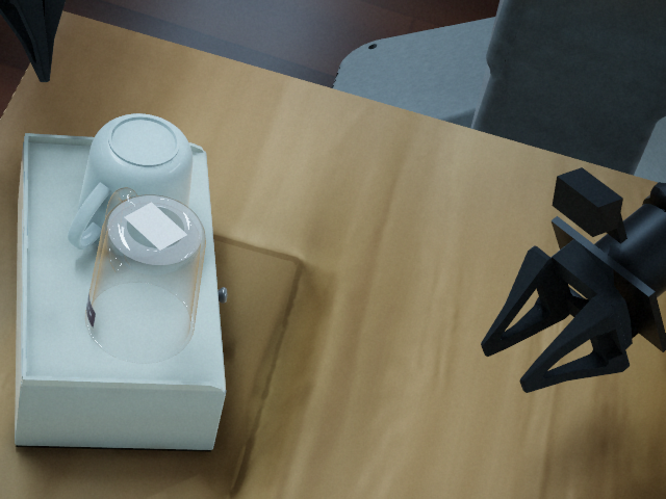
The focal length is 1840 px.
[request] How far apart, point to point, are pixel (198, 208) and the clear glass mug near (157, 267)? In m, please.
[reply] 0.18
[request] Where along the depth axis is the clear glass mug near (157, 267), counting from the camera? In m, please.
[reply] 1.19
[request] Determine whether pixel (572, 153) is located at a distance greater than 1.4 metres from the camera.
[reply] Yes.
